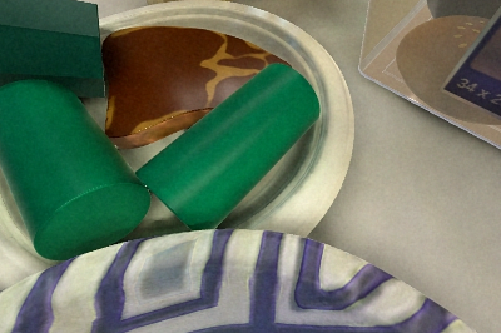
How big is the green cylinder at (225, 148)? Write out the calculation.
Actual size ≈ 5.8 cm
Endpoints: (167, 207), (300, 75)
Size in the image = √((300 − 167)² + (207 − 75)²) = 187 px
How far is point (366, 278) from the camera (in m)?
0.050
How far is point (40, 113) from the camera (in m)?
0.080
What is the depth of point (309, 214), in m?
0.077
